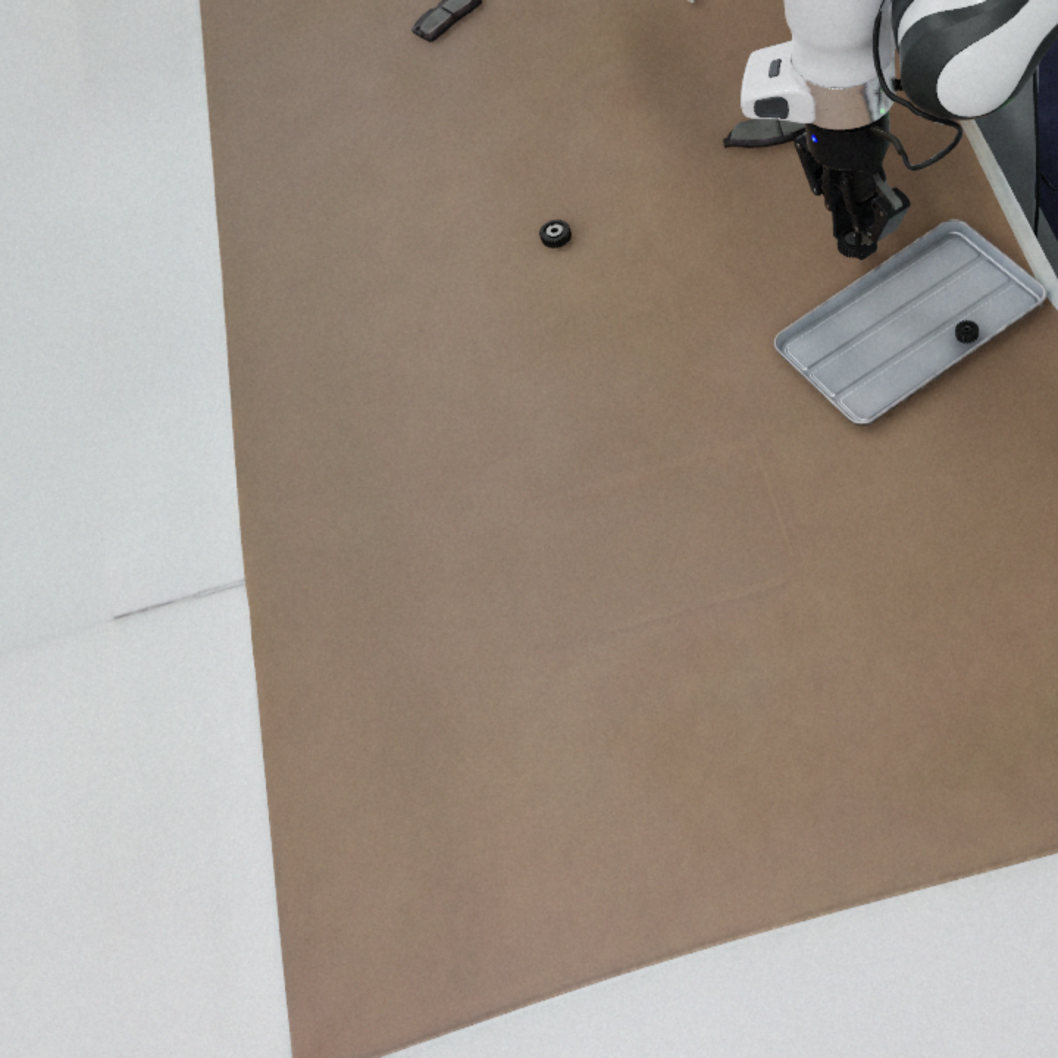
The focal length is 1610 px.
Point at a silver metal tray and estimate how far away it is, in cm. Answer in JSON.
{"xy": [952, 272], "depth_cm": 158.7}
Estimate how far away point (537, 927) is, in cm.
126.7
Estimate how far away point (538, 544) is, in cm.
147.1
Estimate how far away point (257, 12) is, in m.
1.962
